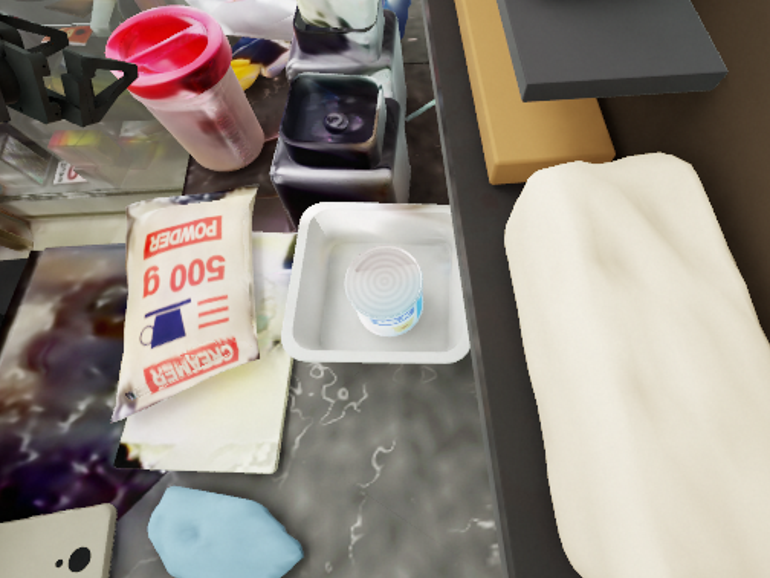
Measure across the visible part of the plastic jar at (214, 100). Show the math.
True size ≈ 14.9 cm
Edges: (175, 138), (236, 79)
Apparent size = √((236 - 175)² + (138 - 79)²) = 85 px
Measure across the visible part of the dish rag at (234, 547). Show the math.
True size ≈ 13.0 cm
Edges: (152, 513), (289, 570)
Apparent size = √((289 - 152)² + (570 - 513)²) = 148 px
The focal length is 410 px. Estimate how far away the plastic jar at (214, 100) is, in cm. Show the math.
Distance = focal length × true size / apparent size = 410 × 14.9 / 85 = 71.9 cm
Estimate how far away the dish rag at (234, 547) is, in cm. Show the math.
Distance = focal length × true size / apparent size = 410 × 13.0 / 148 = 36.0 cm
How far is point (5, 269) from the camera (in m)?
1.093
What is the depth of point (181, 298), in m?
0.399
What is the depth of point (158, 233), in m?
0.430
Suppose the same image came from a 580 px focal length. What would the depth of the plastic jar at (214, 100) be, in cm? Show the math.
Distance = focal length × true size / apparent size = 580 × 14.9 / 85 = 101.7 cm
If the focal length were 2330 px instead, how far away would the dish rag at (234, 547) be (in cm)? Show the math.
Distance = focal length × true size / apparent size = 2330 × 13.0 / 148 = 204.7 cm
